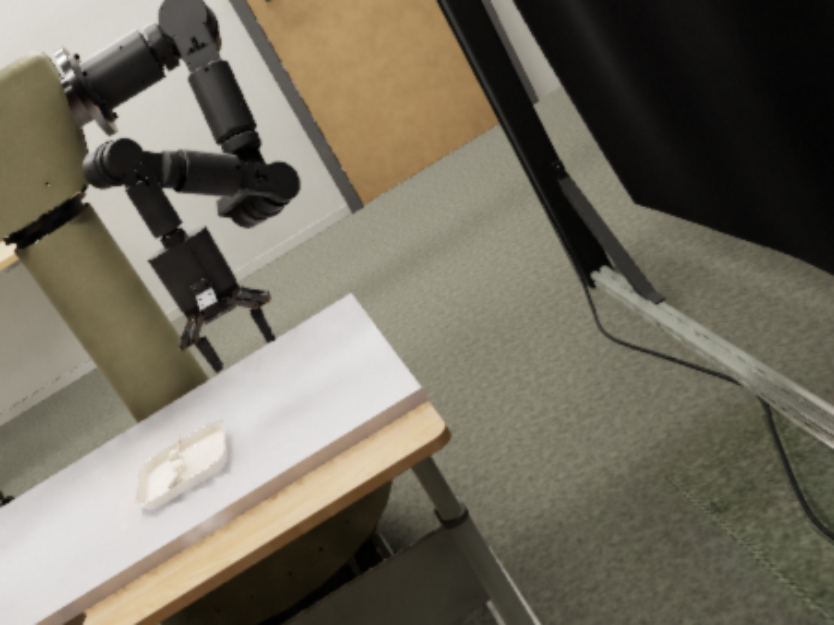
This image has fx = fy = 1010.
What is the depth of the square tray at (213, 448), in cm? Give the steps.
Actual span: about 14.9 cm
Edges: (136, 492), (225, 441)
Span in the image = sqrt((225 - 136)^2 + (492 - 441)^2) = 103 px
Depth = focal length * actual span / span in the image = 1010 * 14.9 / 103 = 146.1 cm
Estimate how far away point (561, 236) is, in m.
2.67
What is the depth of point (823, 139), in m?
1.59
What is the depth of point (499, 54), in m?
2.50
